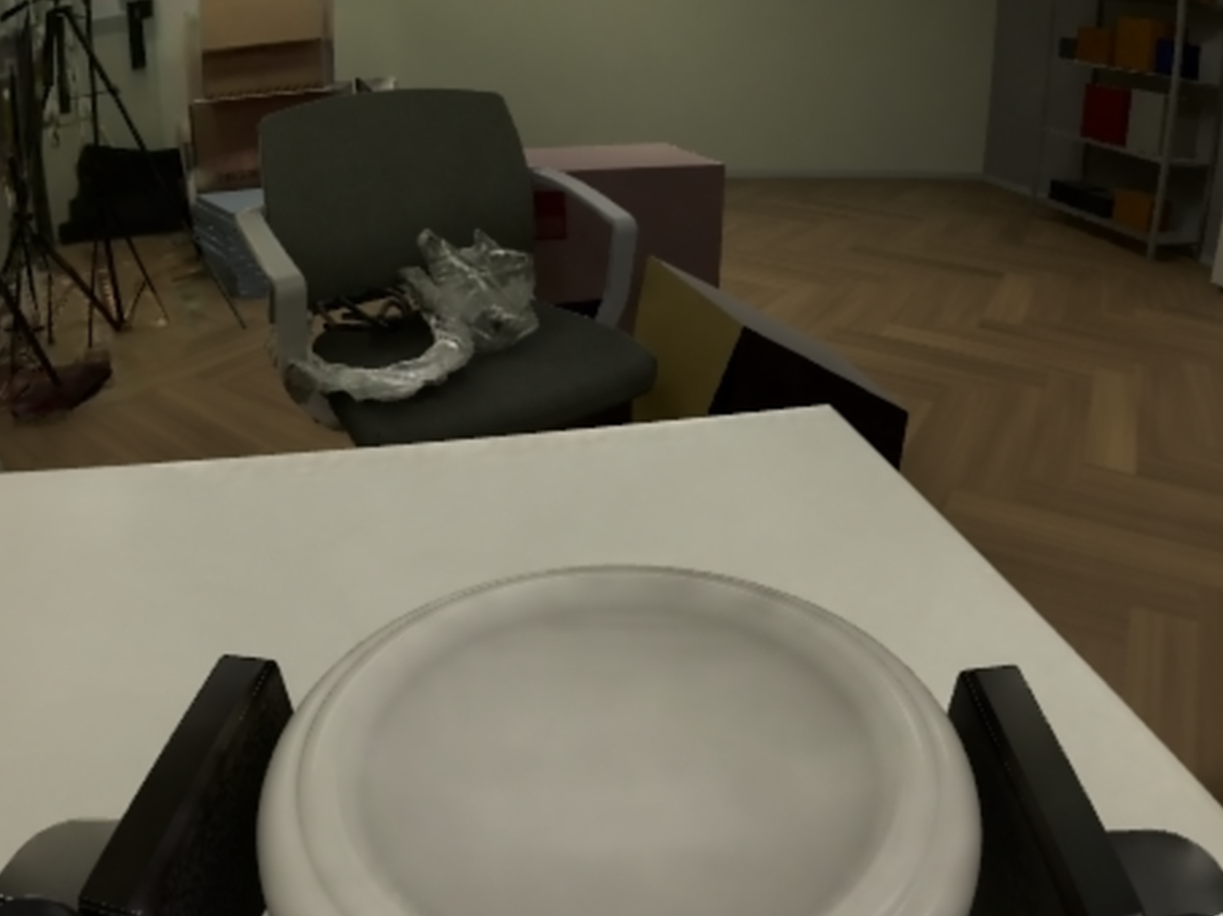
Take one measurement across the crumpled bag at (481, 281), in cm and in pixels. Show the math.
Physical size ≈ 15.7 cm
Opposite edges: (444, 300), (533, 256)
Size in pixels = √((533 − 444)² + (300 − 256)²) = 99 px
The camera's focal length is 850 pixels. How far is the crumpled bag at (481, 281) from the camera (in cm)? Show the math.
Distance = focal length × physical size / size in pixels = 850 × 15.7 / 99 = 134.8 cm
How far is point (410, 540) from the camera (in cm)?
32.7
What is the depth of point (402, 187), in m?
1.387
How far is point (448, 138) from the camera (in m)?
1.429
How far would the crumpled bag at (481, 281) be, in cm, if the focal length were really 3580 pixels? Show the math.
Distance = focal length × physical size / size in pixels = 3580 × 15.7 / 99 = 567.7 cm
